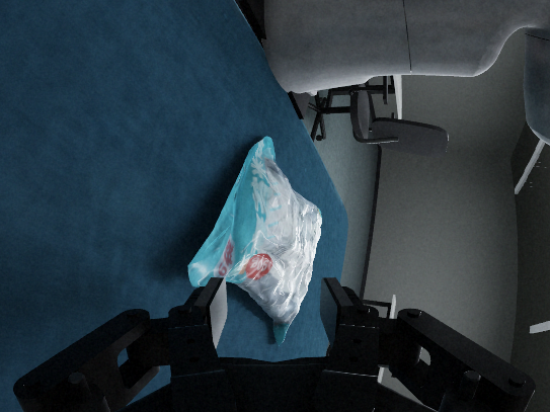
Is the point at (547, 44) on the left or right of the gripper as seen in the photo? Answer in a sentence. With respect to the fingers, the point at (547, 44) is located on the right.
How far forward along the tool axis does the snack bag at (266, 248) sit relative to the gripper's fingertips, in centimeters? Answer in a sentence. Depth-wise, along the approach, the snack bag at (266, 248) lies in front of the fingers by 9.7 cm.
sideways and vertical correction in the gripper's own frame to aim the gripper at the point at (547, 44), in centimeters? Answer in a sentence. To center the point at (547, 44) on the tool axis, the gripper moves 26.2 cm to the right and 20.6 cm up.
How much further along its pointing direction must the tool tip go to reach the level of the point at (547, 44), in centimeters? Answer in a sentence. The remaining forward travel before the fingers are even with the point at (547, 44) is 5.7 cm.
